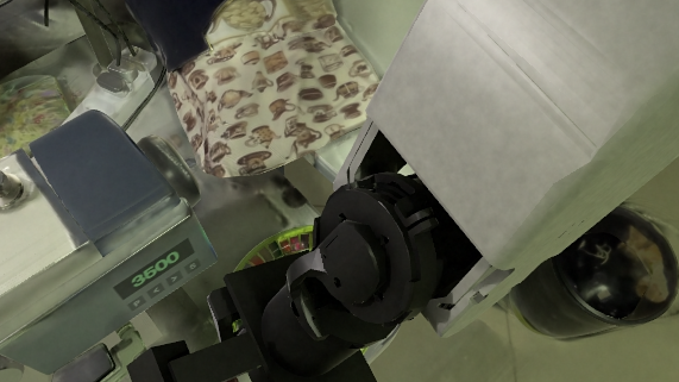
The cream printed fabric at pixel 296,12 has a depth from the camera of 665 millimeters.
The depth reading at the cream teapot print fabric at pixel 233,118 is 601 millimeters.
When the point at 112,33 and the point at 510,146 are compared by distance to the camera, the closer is the point at 510,146.
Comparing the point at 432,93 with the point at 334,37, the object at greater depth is the point at 334,37.
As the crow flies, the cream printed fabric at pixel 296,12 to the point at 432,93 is 486 millimeters.
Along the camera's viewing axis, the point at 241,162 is 586 millimeters out.
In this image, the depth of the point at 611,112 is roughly 171 millimeters.
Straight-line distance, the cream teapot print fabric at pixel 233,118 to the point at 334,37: 164 millimeters.
